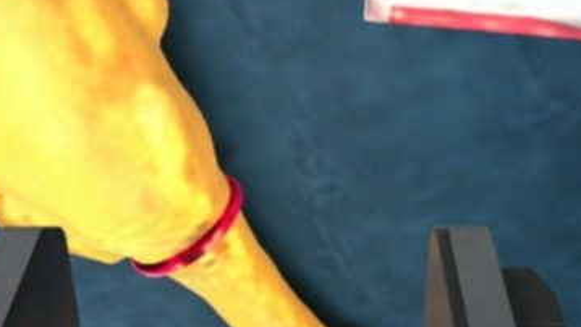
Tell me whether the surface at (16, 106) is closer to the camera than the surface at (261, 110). yes
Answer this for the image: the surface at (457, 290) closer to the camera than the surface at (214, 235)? yes
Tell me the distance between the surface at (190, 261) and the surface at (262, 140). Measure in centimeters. approx. 5.0 centimeters
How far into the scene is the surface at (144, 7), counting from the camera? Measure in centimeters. approx. 28.3 centimeters
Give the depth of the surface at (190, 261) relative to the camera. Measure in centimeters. approx. 30.8 centimeters
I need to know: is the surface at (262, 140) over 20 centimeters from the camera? yes
